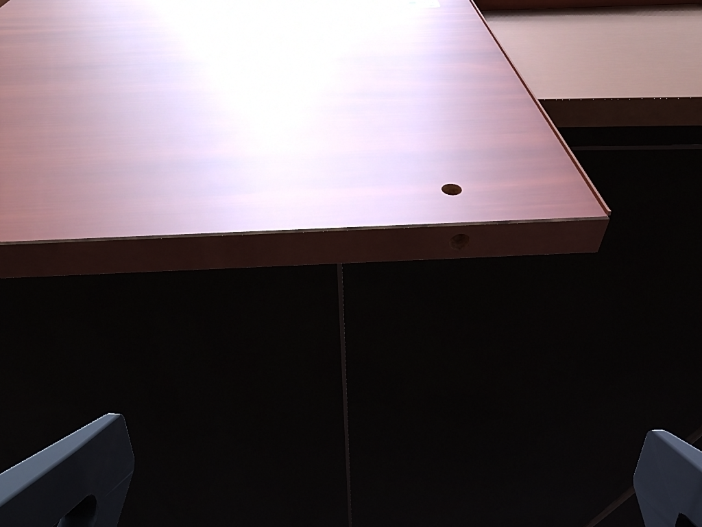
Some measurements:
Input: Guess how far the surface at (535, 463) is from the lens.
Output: approximately 0.663 meters
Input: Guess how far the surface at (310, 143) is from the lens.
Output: approximately 0.247 meters
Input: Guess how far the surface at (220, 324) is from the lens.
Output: approximately 0.499 meters
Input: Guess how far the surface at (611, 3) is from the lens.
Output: approximately 0.423 meters
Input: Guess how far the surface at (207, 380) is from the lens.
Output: approximately 0.555 meters
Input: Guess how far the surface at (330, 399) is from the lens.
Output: approximately 0.576 meters
